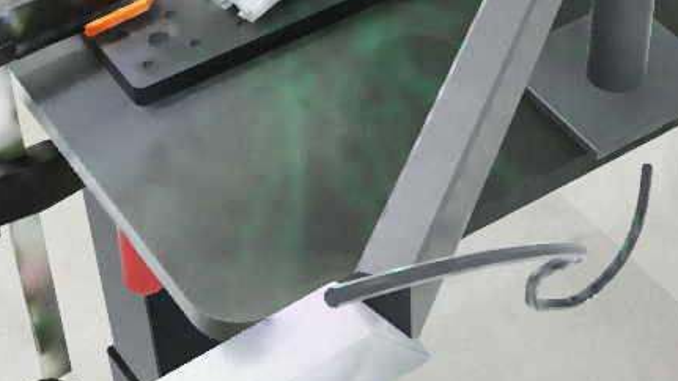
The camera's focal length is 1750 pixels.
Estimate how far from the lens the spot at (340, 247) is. 74.9 cm
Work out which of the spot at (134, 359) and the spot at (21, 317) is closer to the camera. The spot at (134, 359)
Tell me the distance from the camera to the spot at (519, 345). 178.4 cm
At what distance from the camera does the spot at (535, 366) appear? 176.5 cm
